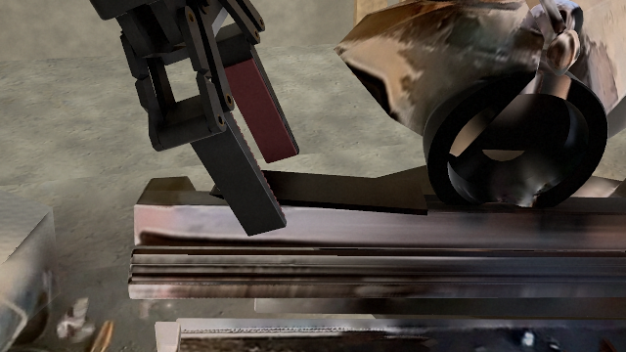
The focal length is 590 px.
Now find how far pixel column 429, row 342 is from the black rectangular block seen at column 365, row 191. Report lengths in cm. 9 centimeters
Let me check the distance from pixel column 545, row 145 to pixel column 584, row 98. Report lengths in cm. 5 centimeters
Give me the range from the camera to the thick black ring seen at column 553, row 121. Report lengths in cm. 33 centimeters
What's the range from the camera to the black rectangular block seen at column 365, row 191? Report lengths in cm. 34 centimeters
